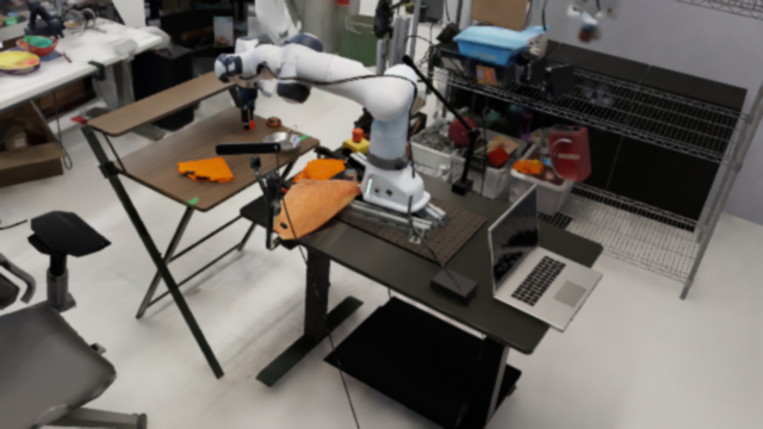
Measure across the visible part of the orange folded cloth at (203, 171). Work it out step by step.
Real span ≈ 15.7 cm
Edges: (182, 175), (228, 168)
Span in pixels = √((228 - 182)² + (175 - 168)²) = 47 px
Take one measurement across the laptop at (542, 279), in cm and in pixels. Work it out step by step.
Real span ≈ 33.5 cm
Edges: (498, 220), (572, 320)
Span in pixels = √((572 - 498)² + (320 - 220)²) = 124 px
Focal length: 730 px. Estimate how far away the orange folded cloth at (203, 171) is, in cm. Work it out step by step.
Depth = focal length × real span / span in pixels = 730 × 15.7 / 47 = 243.9 cm
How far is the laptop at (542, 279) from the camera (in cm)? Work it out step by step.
Depth = focal length × real span / span in pixels = 730 × 33.5 / 124 = 197.2 cm
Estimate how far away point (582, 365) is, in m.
2.90
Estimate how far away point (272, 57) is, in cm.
223.1
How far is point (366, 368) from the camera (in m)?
2.55
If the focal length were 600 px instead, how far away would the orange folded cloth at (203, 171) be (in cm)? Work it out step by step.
Depth = focal length × real span / span in pixels = 600 × 15.7 / 47 = 200.4 cm
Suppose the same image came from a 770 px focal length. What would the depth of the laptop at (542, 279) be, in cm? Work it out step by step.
Depth = focal length × real span / span in pixels = 770 × 33.5 / 124 = 208.0 cm
